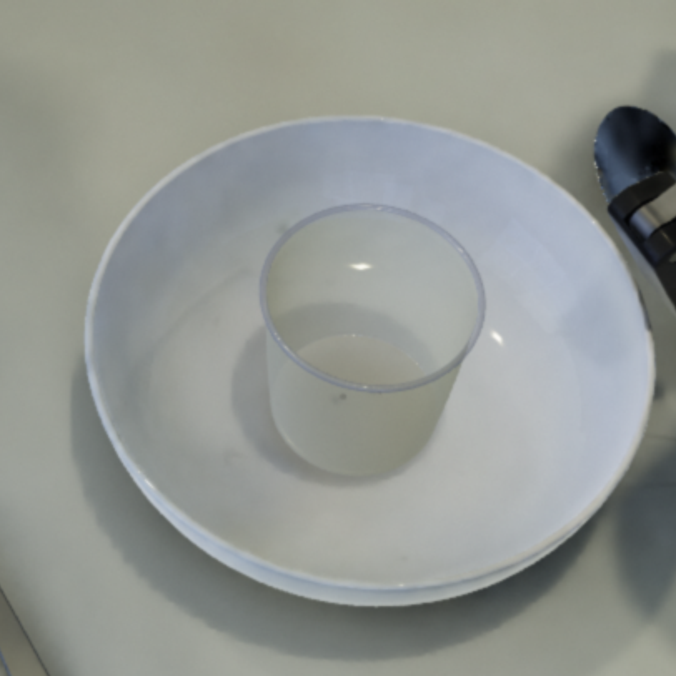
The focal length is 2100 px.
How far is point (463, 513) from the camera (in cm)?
68.7
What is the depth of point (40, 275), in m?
0.722
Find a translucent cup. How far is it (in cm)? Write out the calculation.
Location: (362, 278)
Edges: (298, 454), (412, 213)
Span in pixels = √((412 − 298)² + (454 − 213)²) = 267 px
True span ≈ 8.6 cm
Depth = focal length × true span / span in pixels = 2100 × 8.6 / 267 = 67.6 cm
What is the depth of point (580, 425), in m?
0.697
